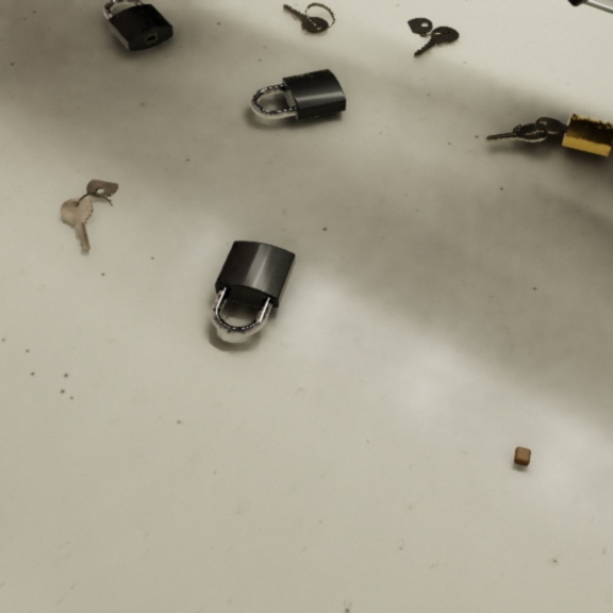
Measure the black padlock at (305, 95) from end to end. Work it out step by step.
Real span ≈ 5.3 cm
Endpoints: (251, 106), (341, 88)
Apparent span = √((341 - 251)² + (106 - 88)²) = 92 px
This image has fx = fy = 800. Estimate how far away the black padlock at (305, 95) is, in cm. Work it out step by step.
Depth = focal length × real span / apparent span = 800 × 5.3 / 92 = 46.1 cm
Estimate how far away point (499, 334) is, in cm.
36.9
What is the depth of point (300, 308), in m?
0.381
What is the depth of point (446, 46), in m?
0.502
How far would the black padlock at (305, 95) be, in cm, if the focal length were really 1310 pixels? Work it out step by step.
Depth = focal length × real span / apparent span = 1310 × 5.3 / 92 = 75.5 cm
